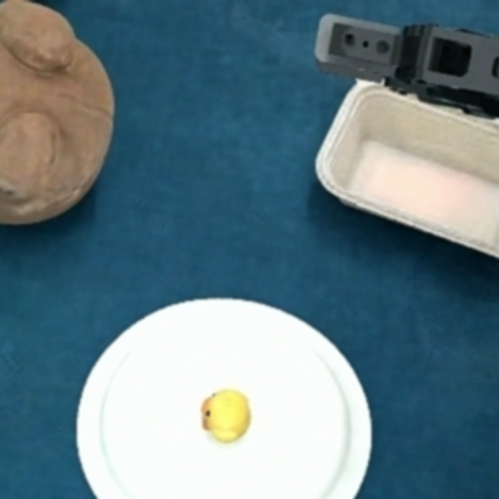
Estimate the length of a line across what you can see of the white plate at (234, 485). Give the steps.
True size ≈ 20.4 cm
Opposite edges: (77, 433), (371, 433)
Size in the image = 371 − 77 = 294 px
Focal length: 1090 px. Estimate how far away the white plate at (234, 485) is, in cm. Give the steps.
Distance from the camera = focal length × true size ÷ size in the image = 1090 × 20.4 ÷ 294 = 75.6 cm
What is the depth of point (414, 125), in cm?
88.3
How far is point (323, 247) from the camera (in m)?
0.845
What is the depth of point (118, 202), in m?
0.838
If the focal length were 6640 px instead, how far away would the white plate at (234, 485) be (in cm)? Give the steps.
Distance from the camera = focal length × true size ÷ size in the image = 6640 × 20.4 ÷ 294 = 460.7 cm
